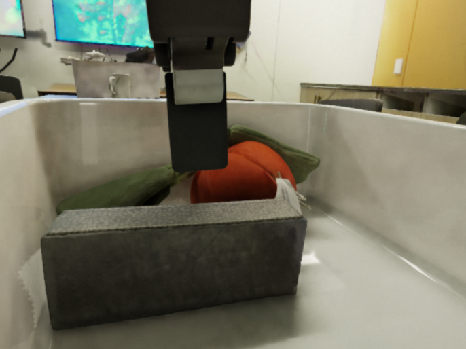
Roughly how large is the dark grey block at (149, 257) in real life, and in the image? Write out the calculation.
Actual span ~ 12.4 cm
Edges: (43, 272), (304, 236)
Apparent span = sqrt((304 - 43)**2 + (272 - 236)**2) = 263 px
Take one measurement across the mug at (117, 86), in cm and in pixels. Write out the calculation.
Actual span ~ 8.8 cm
Edges: (108, 86), (130, 86)
Apparent span = 130 - 108 = 22 px
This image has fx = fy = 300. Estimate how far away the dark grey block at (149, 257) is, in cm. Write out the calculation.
Distance = focal length * actual span / apparent span = 300 * 12.4 / 263 = 14.1 cm
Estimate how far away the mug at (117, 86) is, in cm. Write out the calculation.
Distance = focal length * actual span / apparent span = 300 * 8.8 / 22 = 120.0 cm
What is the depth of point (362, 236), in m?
0.25
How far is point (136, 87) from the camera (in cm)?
135.7
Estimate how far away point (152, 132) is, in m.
0.24
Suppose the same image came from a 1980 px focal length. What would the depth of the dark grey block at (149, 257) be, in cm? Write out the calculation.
Distance = focal length * actual span / apparent span = 1980 * 12.4 / 263 = 93.4 cm
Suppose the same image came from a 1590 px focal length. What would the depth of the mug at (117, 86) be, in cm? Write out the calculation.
Distance = focal length * actual span / apparent span = 1590 * 8.8 / 22 = 636.0 cm
